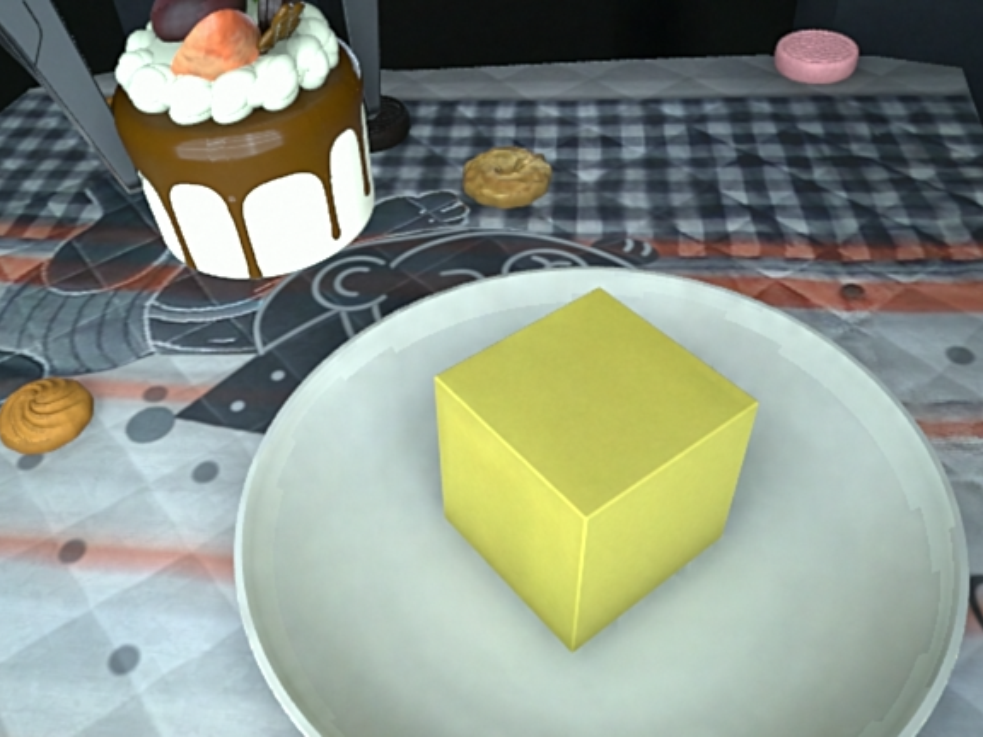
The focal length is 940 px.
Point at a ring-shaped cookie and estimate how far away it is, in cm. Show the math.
Location: (524, 181)
Edges: (462, 177), (551, 177)
Size in the image = 551 - 462 = 89 px
Physical size ≈ 3.9 cm
Depth = focal length × physical size / size in the image = 940 × 3.9 / 89 = 41.2 cm
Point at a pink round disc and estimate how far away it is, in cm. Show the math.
Location: (806, 52)
Edges: (774, 57), (858, 57)
Size in the image = 858 - 774 = 84 px
Physical size ≈ 3.9 cm
Depth = focal length × physical size / size in the image = 940 × 3.9 / 84 = 43.6 cm
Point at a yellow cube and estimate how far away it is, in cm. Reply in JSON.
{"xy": [645, 442], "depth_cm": 22.3}
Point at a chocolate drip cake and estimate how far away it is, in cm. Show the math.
Location: (261, 186)
Edges: (124, 147), (364, 125)
Size in the image = √((364 - 124)² + (147 - 125)²) = 241 px
Physical size ≈ 5.8 cm
Depth = focal length × physical size / size in the image = 940 × 5.8 / 241 = 22.6 cm
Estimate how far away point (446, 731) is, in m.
0.23
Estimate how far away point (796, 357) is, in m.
0.30
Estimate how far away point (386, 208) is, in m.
0.41
